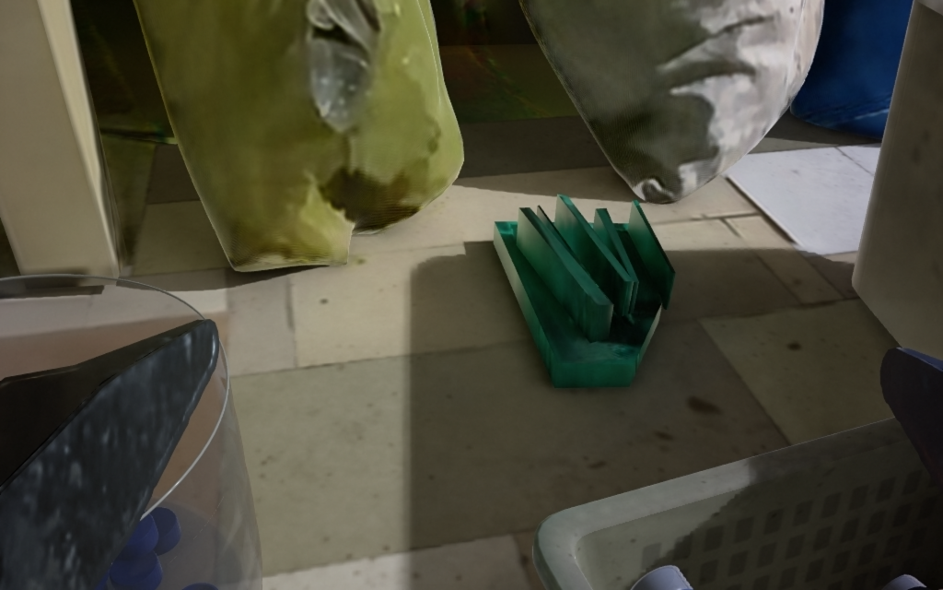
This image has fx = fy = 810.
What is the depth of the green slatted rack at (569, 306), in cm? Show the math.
Physical size ≈ 14.3 cm
Opposite edges: (524, 318), (667, 257)
Apparent size = √((667 − 524)² + (318 − 257)²) = 155 px
Depth = focal length × physical size / apparent size = 810 × 14.3 / 155 = 74.7 cm
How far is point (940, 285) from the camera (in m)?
0.652
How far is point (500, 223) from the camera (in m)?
0.857
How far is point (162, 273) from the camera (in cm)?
81.3
